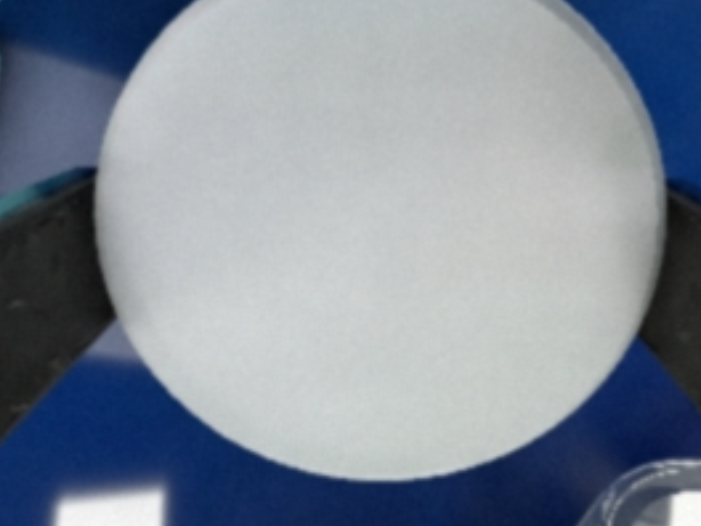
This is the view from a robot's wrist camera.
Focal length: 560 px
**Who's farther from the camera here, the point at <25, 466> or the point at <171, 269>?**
the point at <25, 466>

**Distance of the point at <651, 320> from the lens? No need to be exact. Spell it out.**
eight centimetres

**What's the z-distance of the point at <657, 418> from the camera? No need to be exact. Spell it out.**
twenty-two centimetres

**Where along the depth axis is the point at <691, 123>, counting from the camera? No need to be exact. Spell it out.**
fifteen centimetres

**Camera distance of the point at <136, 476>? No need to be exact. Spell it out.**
seventeen centimetres

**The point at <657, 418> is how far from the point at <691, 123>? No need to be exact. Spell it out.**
twelve centimetres

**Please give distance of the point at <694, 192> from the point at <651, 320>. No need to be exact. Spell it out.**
two centimetres

